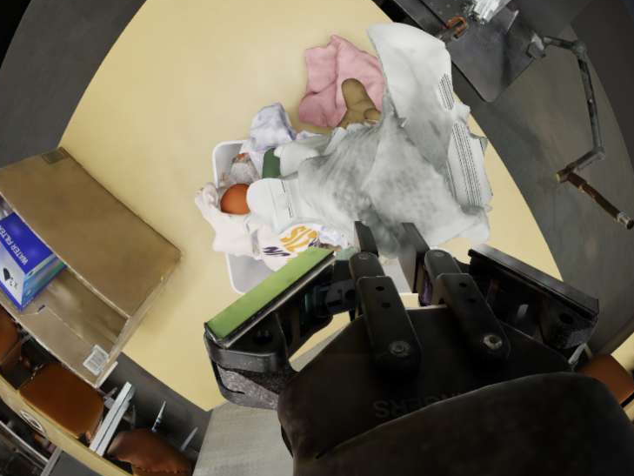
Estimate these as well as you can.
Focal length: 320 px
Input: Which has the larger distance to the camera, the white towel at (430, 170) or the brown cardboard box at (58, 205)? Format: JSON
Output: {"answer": "brown cardboard box"}
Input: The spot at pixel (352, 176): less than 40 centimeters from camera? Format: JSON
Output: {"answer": true}
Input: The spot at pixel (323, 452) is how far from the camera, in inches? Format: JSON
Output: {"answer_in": 2.1}
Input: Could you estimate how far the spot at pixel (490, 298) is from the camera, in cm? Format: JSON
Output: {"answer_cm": 12.6}
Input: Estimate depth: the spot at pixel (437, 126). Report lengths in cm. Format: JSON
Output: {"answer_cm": 18.2}
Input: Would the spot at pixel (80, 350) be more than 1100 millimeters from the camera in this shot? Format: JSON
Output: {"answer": false}
